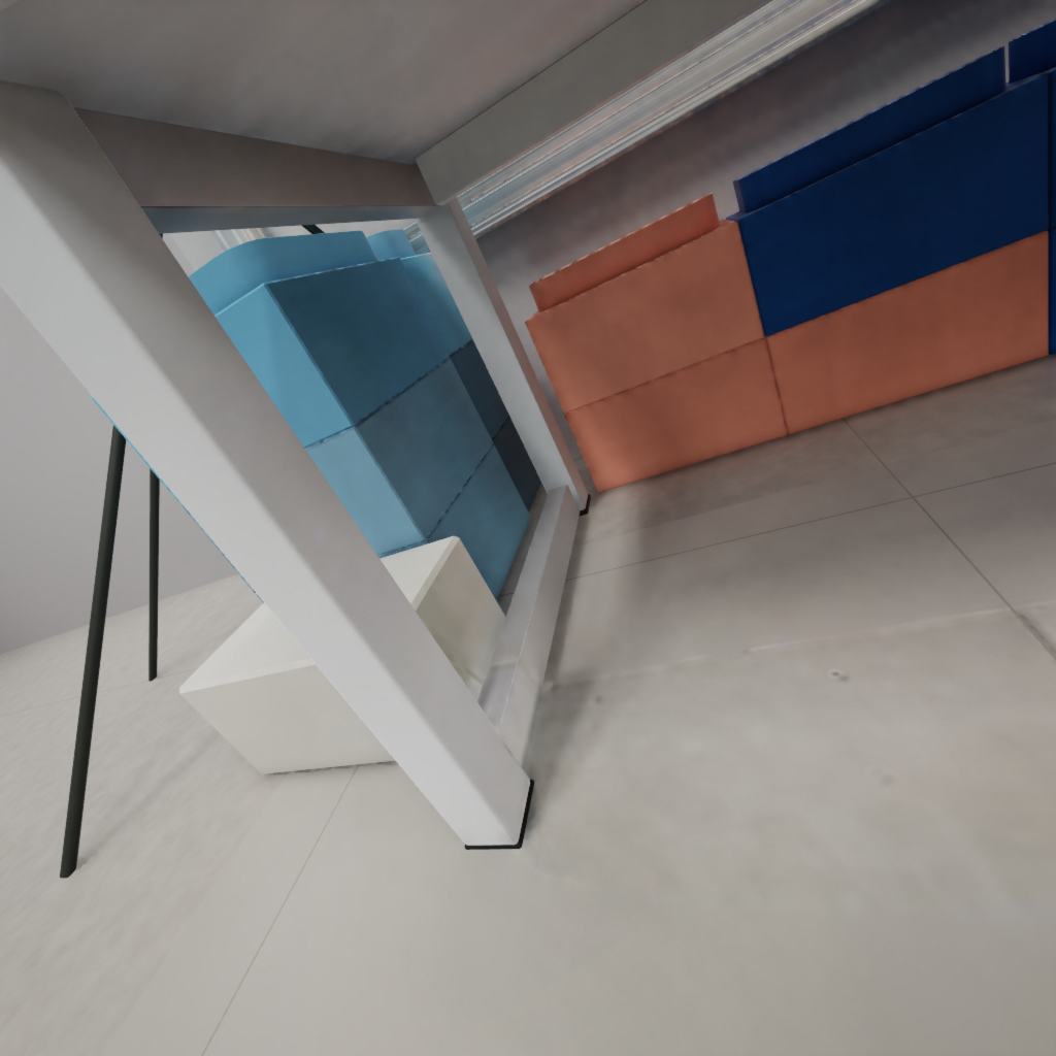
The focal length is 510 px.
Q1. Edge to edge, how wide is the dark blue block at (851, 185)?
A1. roughly 19.5 cm

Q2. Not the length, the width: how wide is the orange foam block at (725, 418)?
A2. roughly 14.9 cm

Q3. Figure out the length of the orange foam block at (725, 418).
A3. roughly 29.8 cm

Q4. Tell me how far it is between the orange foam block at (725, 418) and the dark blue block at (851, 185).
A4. roughly 29.8 cm

